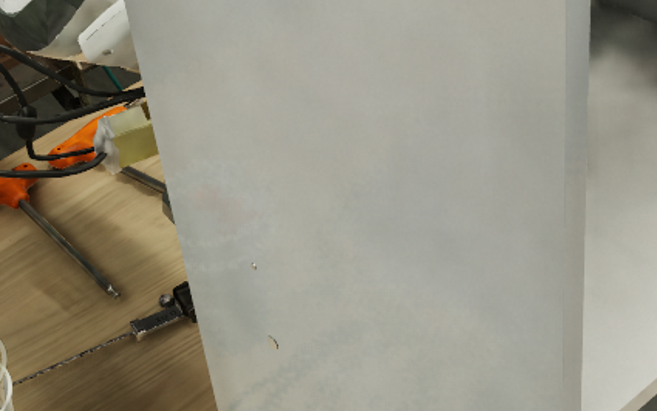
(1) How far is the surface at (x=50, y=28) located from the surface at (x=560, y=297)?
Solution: The Euclidean distance from the surface at (x=50, y=28) to the surface at (x=560, y=297) measures 48 cm.
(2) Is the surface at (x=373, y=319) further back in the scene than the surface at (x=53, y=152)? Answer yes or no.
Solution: no
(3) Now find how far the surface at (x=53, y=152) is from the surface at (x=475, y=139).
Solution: The distance separating the surface at (x=475, y=139) and the surface at (x=53, y=152) is roughly 85 cm.
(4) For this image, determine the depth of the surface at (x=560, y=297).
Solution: The estimated depth of the surface at (x=560, y=297) from the camera is 52 cm.
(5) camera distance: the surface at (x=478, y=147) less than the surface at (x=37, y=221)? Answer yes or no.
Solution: yes
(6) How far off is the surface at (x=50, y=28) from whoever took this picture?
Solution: The distance between the lens and the surface at (x=50, y=28) is 89 cm.
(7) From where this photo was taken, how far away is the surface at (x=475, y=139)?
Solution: The surface at (x=475, y=139) has a depth from the camera of 52 cm.
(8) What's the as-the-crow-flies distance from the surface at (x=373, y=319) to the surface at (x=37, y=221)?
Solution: The real-world distance between the surface at (x=373, y=319) and the surface at (x=37, y=221) is approximately 65 cm.
